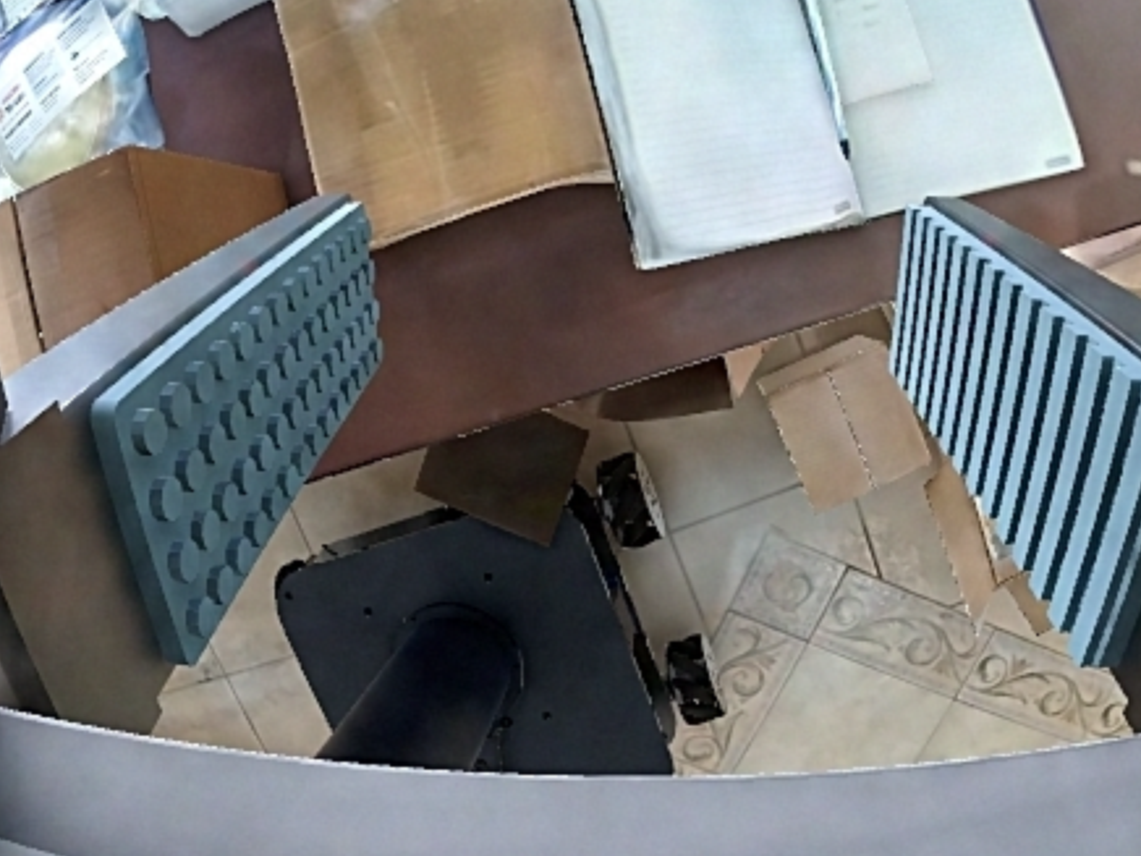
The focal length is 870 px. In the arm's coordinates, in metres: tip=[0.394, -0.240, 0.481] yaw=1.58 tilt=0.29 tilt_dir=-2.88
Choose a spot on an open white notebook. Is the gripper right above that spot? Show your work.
Open white notebook: pixel (715, 119)
Going straight down, the gripper lands at: (680, 270)
Error right in the picture ≈ 0.022 m
Error up in the picture ≈ 0.095 m
Picture right, in the arm's axes = (cos(yaw), sin(yaw)) = (cos(1.58), sin(1.58)) = (-0.009, 1.000)
Picture up, in the arm's axes = (-sin(yaw), cos(yaw)) = (-1.000, -0.009)
Move = error right × picture right + error up × picture up = 0.022 × (-0.009, 1.000) + 0.095 × (-1.000, -0.009) = (-0.095, 0.021) m
Goal = tip + move = (0.394, -0.240) + (-0.095, 0.021) = (0.299, -0.219) m
Distance to move = √((-0.095)² + 0.021²) = 0.097 m
Lined up (within 0.02 m)? 0.097 ≥ 0.02, so no
